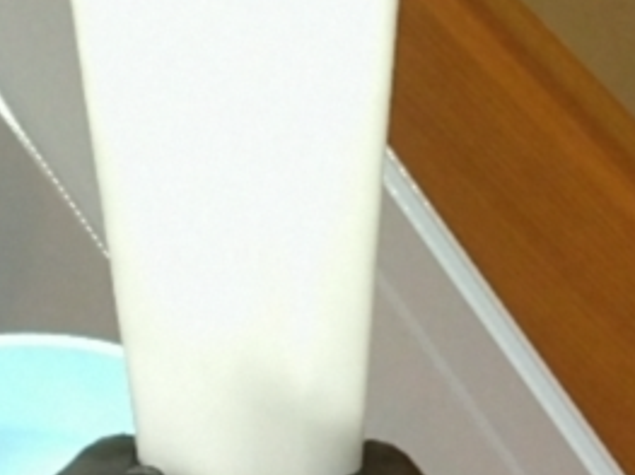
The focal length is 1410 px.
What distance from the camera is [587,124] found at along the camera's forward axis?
1.089 feet

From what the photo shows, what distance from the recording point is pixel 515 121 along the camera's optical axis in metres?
0.326

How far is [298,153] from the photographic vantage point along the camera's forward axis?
7.9 cm

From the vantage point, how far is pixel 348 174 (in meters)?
0.080

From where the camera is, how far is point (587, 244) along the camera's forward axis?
1.067 ft

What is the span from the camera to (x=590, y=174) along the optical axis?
32.9 cm

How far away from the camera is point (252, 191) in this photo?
0.080 metres

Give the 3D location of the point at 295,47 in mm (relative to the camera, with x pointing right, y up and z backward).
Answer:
(-1, 10, -76)

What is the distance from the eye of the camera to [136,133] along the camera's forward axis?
0.258 feet

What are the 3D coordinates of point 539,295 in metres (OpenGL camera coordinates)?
(0.050, -0.013, -0.318)

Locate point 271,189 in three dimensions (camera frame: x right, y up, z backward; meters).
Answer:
(-0.003, 0.003, -0.080)

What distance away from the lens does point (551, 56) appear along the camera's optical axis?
333 mm
